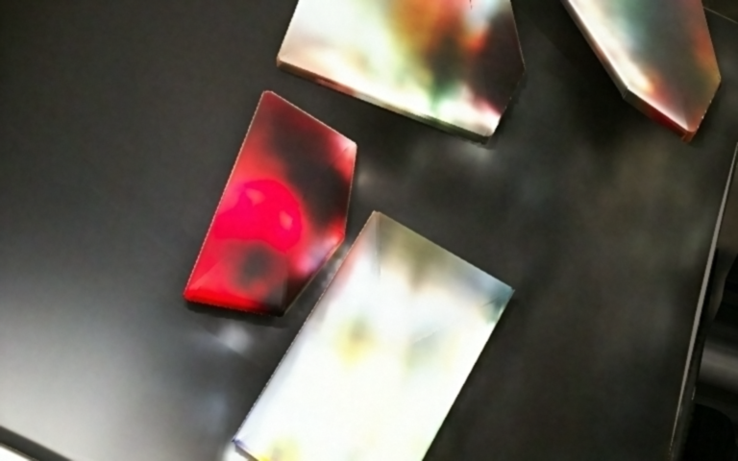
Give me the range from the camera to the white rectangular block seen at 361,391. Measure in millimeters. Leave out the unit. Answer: 619
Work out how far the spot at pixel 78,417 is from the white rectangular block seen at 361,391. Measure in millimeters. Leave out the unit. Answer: 62
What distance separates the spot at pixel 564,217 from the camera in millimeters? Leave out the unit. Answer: 667
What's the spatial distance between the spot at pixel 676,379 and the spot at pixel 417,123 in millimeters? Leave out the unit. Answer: 87
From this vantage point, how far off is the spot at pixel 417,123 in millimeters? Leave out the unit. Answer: 674
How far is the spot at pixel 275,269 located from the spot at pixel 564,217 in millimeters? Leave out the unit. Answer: 75
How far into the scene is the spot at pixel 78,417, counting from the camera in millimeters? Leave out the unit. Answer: 601
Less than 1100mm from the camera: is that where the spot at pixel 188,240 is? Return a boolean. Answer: true
